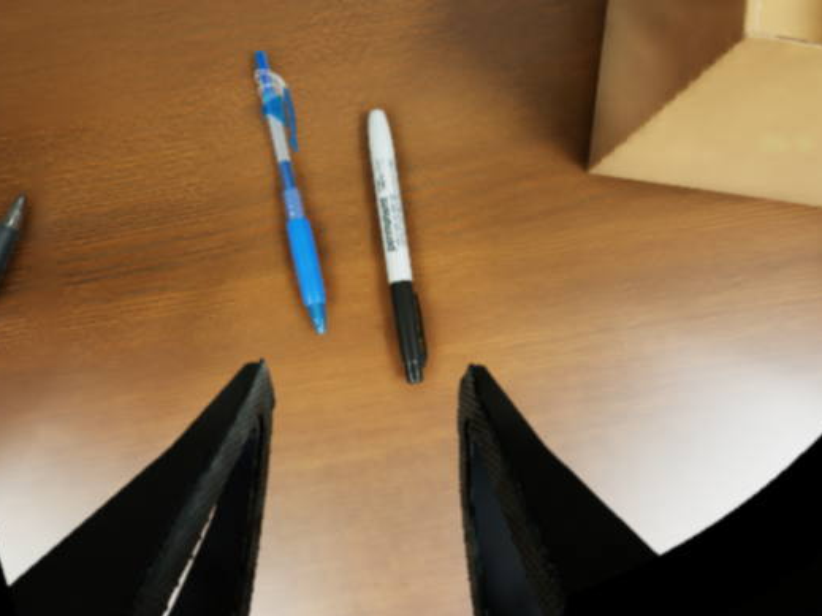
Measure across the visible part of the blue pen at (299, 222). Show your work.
True size ≈ 14.2 cm
Edges: (267, 58), (322, 333)
Apparent size = √((322 - 267)² + (333 - 58)²) = 280 px
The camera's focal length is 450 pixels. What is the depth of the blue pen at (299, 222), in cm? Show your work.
Depth = focal length × true size / apparent size = 450 × 14.2 / 280 = 22.8 cm
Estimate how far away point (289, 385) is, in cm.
22.4
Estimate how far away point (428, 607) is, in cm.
21.6
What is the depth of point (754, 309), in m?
0.23
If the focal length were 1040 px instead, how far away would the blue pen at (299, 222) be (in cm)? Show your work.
Depth = focal length × true size / apparent size = 1040 × 14.2 / 280 = 52.7 cm
